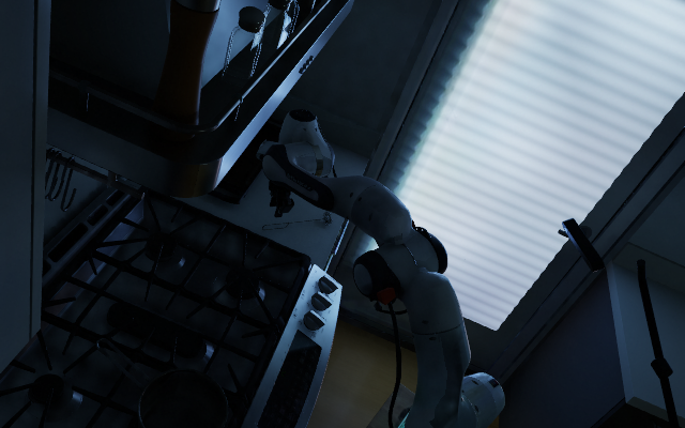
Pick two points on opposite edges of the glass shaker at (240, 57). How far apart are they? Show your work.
Real size ≈ 7.3 cm
Edges: (233, 84), (248, 32)
Apparent size = √((248 - 233)² + (84 - 32)²) = 54 px
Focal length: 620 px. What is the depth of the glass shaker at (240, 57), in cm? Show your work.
Depth = focal length · real size / apparent size = 620 · 7.3 / 54 = 83.8 cm
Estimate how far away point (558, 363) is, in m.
2.41
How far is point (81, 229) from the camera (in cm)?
152.6
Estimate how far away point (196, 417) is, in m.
1.27
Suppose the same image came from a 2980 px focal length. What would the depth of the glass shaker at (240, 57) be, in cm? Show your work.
Depth = focal length · real size / apparent size = 2980 · 7.3 / 54 = 402.9 cm
